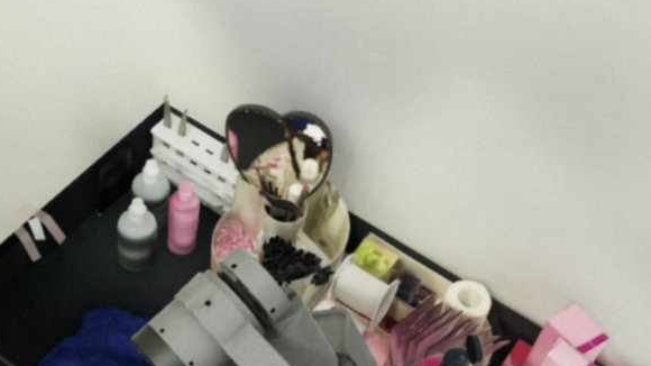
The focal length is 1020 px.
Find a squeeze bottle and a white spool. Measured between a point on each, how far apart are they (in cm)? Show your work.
Squeeze bottle: pixel (143, 241), depth ≈ 115.0 cm
White spool: pixel (379, 298), depth ≈ 109.2 cm
Gap in the image plane ≈ 26.7 cm
Depth gap = 115.0 − 109.2 = 5.8 cm
Straight-line distance = √(gap in the image plane² + depth gap²) = √(26.7² + 5.8²) = 27.3 cm
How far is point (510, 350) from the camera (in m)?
1.163
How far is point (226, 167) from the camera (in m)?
1.216
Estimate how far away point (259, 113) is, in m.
1.056
